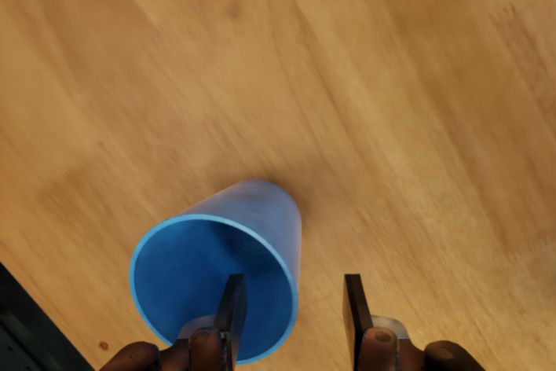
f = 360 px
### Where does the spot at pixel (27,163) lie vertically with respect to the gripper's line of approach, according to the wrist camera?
1.3 inches up in the tool frame.

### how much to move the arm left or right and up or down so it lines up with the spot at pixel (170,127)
That's 3.1 inches to the left and 2.4 inches up.

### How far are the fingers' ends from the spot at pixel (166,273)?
I estimate 2.7 inches.

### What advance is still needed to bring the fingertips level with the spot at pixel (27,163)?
3.9 inches in the pointing direction.

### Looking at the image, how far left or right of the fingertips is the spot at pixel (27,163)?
7.4 inches to the left or so.

